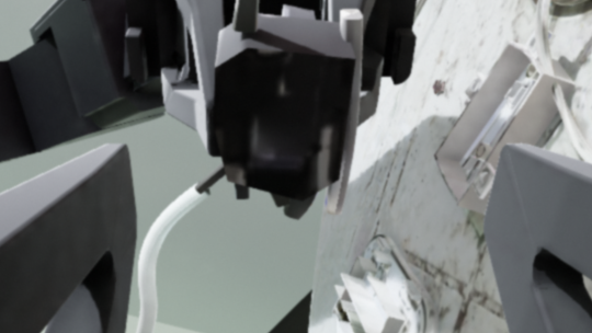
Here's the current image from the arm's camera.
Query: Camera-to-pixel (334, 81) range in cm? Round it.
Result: 12
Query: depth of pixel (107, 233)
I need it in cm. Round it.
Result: 7
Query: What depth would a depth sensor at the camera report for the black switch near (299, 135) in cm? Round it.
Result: 13
